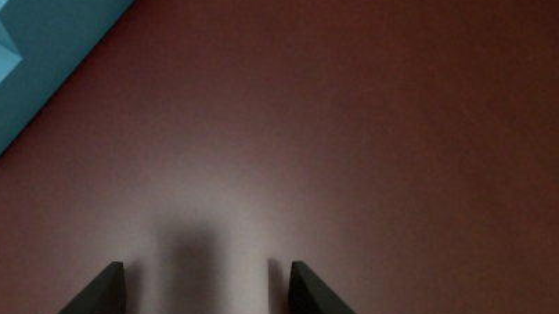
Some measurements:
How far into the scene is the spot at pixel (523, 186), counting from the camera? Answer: 17.9 centimeters
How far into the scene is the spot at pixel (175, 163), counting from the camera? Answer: 15.5 centimeters
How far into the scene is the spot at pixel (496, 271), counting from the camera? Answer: 16.7 centimeters
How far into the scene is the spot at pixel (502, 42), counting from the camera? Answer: 19.8 centimeters
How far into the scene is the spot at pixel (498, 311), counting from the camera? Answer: 16.3 centimeters
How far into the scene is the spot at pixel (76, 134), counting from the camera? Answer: 15.0 centimeters
